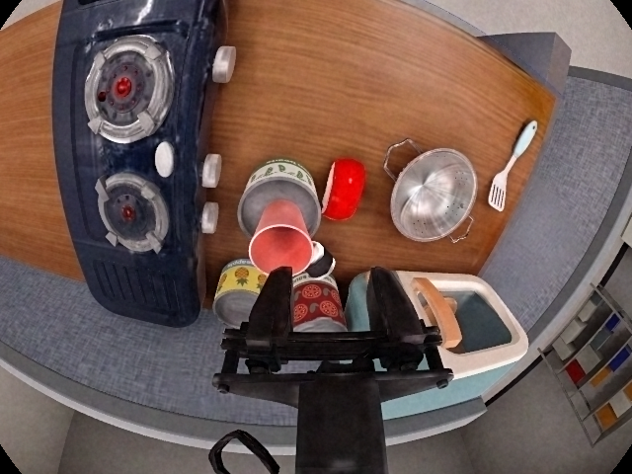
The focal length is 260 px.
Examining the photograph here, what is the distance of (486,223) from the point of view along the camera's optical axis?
293 mm

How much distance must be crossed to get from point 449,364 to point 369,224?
16.5 centimetres

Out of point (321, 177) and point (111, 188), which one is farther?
point (321, 177)

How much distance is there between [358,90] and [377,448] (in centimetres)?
24.1

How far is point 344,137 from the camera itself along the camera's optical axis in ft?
0.73

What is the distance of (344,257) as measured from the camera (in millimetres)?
297

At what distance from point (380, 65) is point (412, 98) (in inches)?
1.68

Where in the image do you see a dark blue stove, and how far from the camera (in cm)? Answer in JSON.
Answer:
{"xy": [138, 173], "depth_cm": 17.7}

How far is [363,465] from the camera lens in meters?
0.06

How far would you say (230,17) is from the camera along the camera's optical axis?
154mm

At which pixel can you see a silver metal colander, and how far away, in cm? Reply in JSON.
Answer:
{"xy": [413, 193], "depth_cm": 25.6}

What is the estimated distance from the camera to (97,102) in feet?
0.44

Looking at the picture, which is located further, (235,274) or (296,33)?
(235,274)

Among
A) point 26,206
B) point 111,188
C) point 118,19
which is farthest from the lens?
point 26,206

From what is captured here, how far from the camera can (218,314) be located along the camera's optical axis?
0.26 metres

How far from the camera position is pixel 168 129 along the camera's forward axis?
16.3 cm

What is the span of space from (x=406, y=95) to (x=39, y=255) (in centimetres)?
54.7

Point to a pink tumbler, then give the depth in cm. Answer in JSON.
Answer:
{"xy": [278, 230], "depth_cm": 21.6}

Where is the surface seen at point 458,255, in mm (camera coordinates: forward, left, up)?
(317, -194, -25)

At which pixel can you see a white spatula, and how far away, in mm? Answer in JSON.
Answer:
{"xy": [526, 135], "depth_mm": 219}

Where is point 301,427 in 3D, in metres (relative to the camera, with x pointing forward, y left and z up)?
(0.070, 0.005, -0.063)
